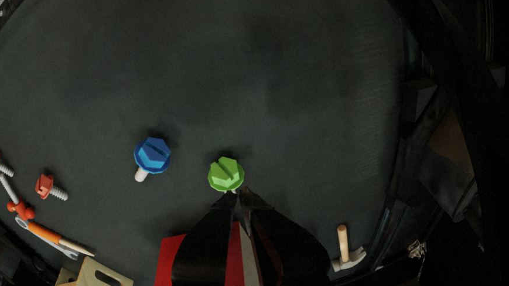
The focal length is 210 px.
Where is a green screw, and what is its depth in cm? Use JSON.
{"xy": [218, 178], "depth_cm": 18.6}
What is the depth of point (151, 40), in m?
0.145
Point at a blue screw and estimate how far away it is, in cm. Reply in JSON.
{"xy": [154, 154], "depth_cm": 17.4}
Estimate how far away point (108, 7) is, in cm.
12.5
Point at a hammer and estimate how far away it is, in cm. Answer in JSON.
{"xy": [337, 264], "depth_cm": 34.7}
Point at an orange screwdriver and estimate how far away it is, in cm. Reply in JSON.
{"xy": [46, 234], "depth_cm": 28.5}
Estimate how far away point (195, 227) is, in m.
0.095
